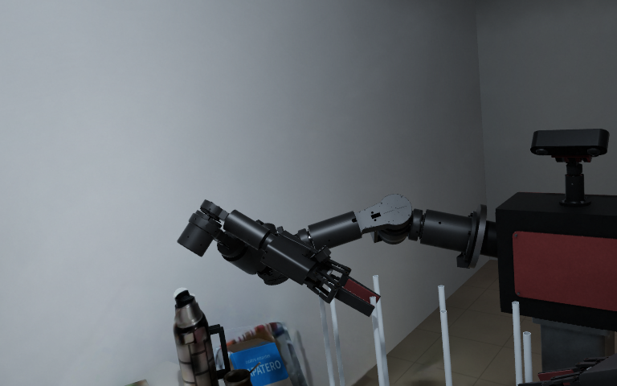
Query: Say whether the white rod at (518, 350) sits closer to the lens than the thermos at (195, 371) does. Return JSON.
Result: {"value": true}
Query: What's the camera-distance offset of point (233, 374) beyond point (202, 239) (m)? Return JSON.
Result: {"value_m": 0.54}
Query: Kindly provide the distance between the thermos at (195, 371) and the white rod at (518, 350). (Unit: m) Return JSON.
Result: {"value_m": 0.95}
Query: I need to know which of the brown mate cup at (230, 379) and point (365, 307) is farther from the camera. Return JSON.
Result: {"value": "brown mate cup at (230, 379)"}
